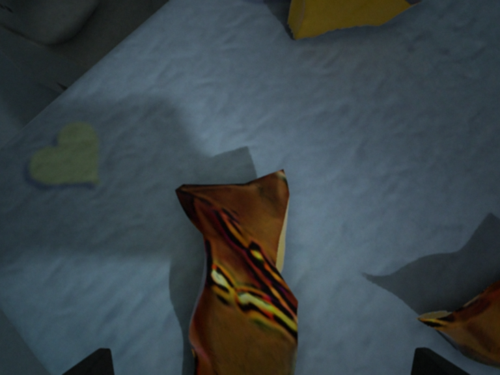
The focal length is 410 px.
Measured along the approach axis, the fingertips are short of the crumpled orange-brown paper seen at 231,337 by 0.059 m.
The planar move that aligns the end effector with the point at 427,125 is 0.095 m right and 0.033 m up.
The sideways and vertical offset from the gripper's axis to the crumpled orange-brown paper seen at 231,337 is 0.010 m left and 0.041 m down.
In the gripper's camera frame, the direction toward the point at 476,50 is up.
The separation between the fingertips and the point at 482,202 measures 0.170 m.
